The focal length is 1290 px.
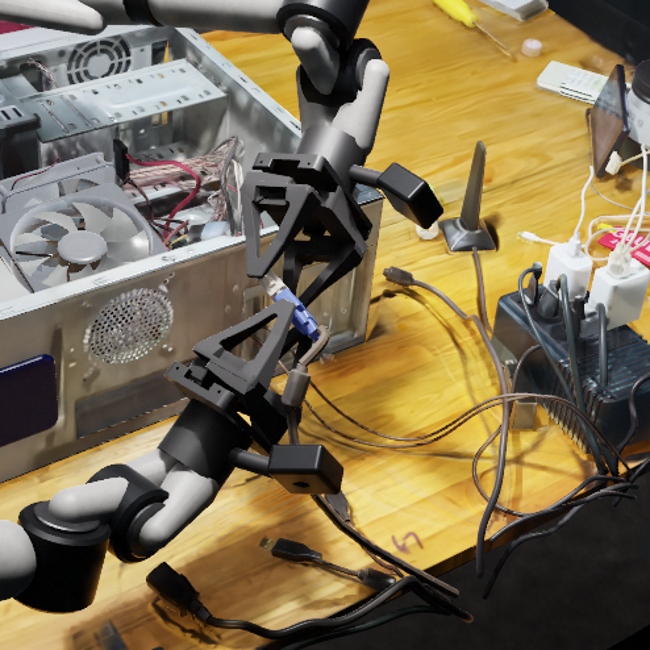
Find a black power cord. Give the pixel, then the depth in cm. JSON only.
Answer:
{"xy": [167, 587], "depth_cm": 100.2}

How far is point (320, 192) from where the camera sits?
3.342 feet

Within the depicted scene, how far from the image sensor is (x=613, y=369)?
1.179 metres

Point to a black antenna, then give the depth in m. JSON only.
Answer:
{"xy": [467, 229], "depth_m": 1.431}

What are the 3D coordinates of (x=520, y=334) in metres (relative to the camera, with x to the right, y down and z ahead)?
(0.185, 0.009, 1.231)

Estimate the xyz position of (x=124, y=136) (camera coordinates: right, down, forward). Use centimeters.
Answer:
(-23.2, -21.8, 148.6)

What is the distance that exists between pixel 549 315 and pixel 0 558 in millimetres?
600

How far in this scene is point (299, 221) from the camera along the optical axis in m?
0.988

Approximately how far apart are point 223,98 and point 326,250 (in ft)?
1.295

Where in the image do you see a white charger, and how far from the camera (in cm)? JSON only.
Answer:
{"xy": [620, 304], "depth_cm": 120.8}

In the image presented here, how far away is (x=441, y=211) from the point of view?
1002 mm

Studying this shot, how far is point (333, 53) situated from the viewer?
1024 millimetres

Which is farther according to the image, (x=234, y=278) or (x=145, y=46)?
(x=145, y=46)

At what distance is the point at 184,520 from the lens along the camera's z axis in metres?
0.917

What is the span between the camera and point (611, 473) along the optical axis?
116.2 cm

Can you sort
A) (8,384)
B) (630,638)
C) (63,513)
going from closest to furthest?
(63,513) → (8,384) → (630,638)

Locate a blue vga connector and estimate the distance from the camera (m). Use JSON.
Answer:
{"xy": [304, 316], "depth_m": 0.971}

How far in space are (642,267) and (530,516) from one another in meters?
0.272

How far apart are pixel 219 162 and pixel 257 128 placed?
54mm

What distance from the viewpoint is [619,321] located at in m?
1.223

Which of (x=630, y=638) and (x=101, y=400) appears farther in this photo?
(x=630, y=638)
